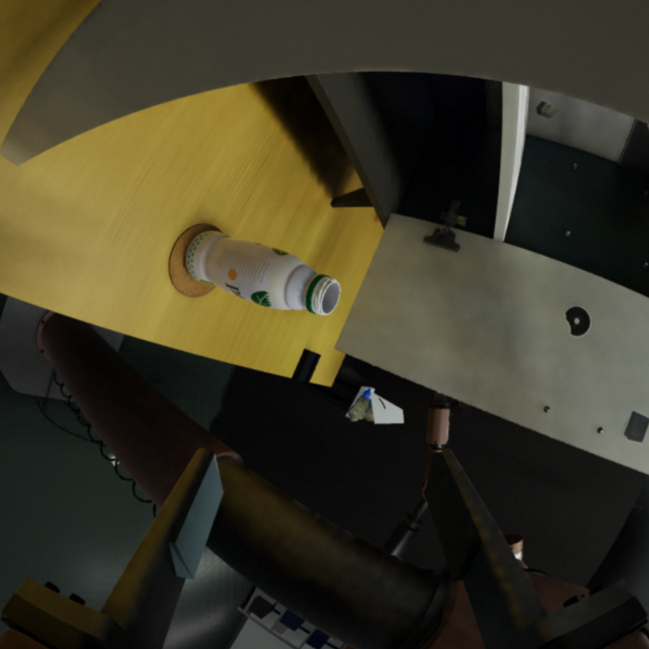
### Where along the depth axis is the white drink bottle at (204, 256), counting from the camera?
0.371 meters

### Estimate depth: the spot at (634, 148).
0.363 meters

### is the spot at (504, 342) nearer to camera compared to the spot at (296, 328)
yep

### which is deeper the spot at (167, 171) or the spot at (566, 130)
the spot at (566, 130)

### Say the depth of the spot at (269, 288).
0.327 meters

